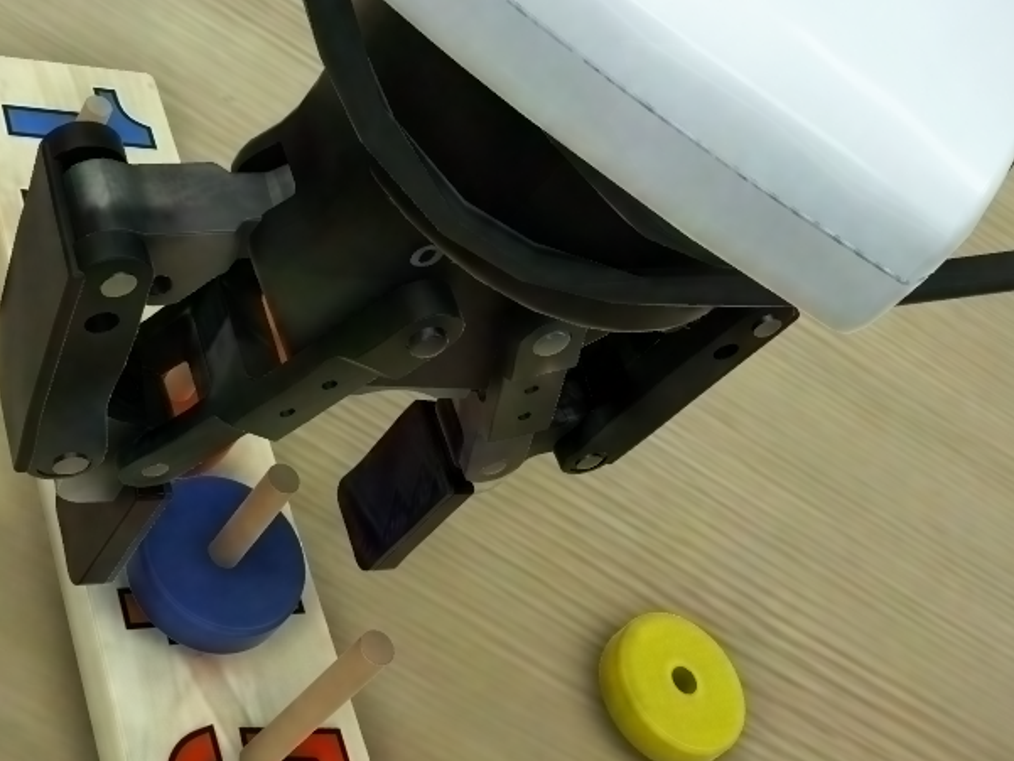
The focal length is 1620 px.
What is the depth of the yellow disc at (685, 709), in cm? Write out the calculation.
Real span: about 3.7 cm
Opposite edges: (624, 627), (720, 755)
Apparent span = sqrt((720 - 624)^2 + (755 - 627)^2) = 160 px
Distance = focal length * real span / apparent span = 1620 * 3.7 / 160 = 37.5 cm
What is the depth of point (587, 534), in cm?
42.4
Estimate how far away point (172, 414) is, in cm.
28.0
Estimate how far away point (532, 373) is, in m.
0.27
